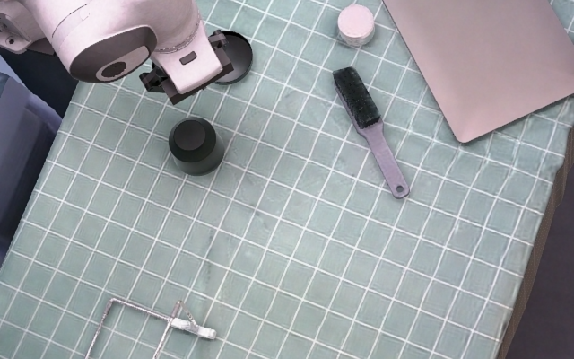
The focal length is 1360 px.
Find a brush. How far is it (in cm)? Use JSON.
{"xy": [370, 122], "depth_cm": 194.2}
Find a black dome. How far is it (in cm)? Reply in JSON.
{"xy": [187, 141], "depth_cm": 191.6}
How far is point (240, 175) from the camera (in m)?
1.961
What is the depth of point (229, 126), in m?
1.988
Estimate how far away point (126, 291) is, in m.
1.928
